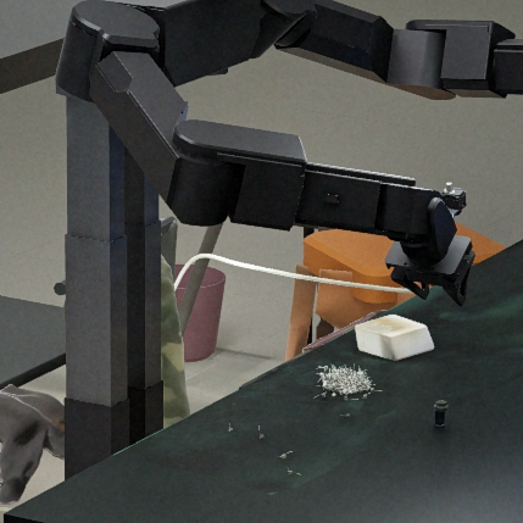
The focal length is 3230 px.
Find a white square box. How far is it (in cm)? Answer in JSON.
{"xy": [394, 343], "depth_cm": 451.4}
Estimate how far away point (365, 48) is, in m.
4.772
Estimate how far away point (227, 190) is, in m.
4.020
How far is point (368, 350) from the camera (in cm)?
454.6
